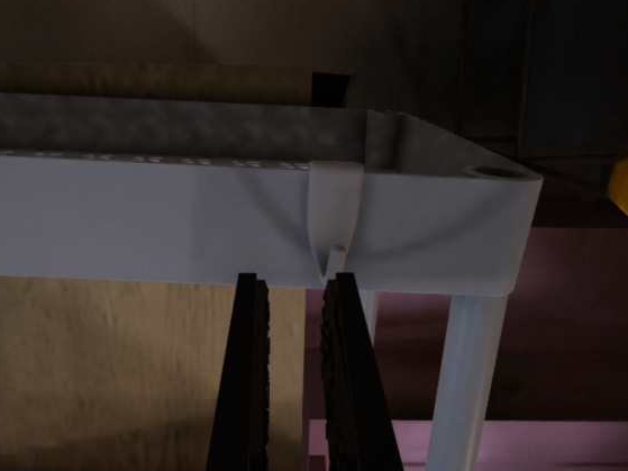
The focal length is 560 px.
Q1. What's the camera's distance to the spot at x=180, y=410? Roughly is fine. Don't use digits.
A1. forty centimetres

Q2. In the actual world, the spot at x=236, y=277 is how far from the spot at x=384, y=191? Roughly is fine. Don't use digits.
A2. five centimetres

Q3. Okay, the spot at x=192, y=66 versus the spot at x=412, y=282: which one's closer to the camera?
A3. the spot at x=412, y=282

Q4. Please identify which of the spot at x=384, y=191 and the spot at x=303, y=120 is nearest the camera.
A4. the spot at x=384, y=191

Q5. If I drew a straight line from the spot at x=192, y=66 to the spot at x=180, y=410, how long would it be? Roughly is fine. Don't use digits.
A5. twenty-four centimetres

